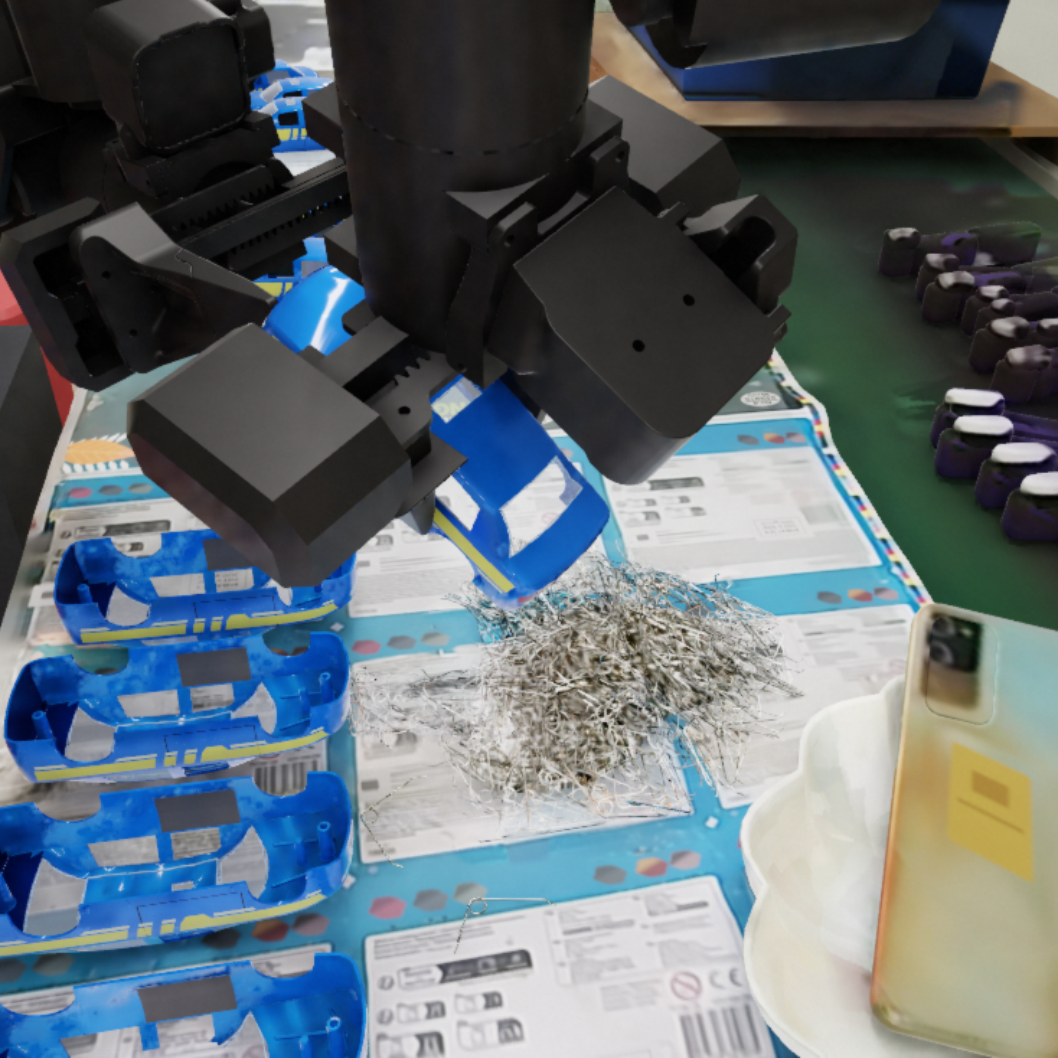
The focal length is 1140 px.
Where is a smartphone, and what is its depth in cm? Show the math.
Pixel: (1005, 815)
Endpoints: (978, 1053), (1025, 624)
Apparent size = √((1025 − 978)² + (1053 − 624)²) = 432 px
Physical size ≈ 16.0 cm
Depth = focal length × physical size ÷ apparent size = 1140 × 16.0 ÷ 432 = 42.2 cm
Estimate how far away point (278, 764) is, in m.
0.48
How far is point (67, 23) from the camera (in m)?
0.46
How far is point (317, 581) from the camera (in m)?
0.27
